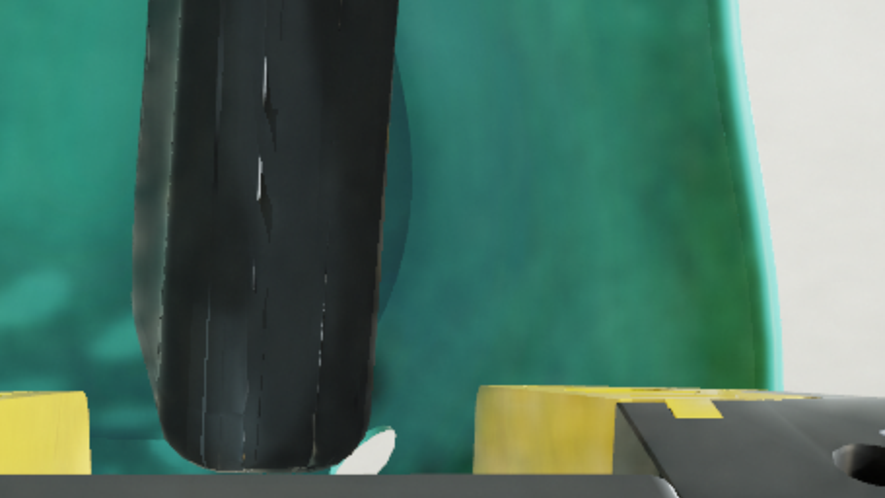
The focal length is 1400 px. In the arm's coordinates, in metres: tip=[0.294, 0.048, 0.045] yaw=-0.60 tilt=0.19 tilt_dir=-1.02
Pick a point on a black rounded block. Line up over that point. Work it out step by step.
Black rounded block: at (220, 139)
Spot straight below the gripper: (258, 370)
Offset right in the image ≈ -0.005 m
Offset up in the image ≈ 0.033 m
Image right, in the arm's axes = (cos(yaw), sin(yaw)) = (cos(-0.60), sin(-0.60)) = (0.825, -0.565)
Image up, in the arm's axes = (-sin(yaw), cos(yaw)) = (0.565, 0.825)
Move = offset right × image right + offset up × image up = -0.005 × (0.825, -0.565) + 0.033 × (0.565, 0.825) = (0.015, 0.030) m
Target = tip + move = (0.294, 0.048) + (0.015, 0.030) = (0.309, 0.078) m
Distance to move = √(0.015² + 0.030²) = 0.034 m
Lined up already (within 0.02 m)? 0.034 ≥ 0.02, so no
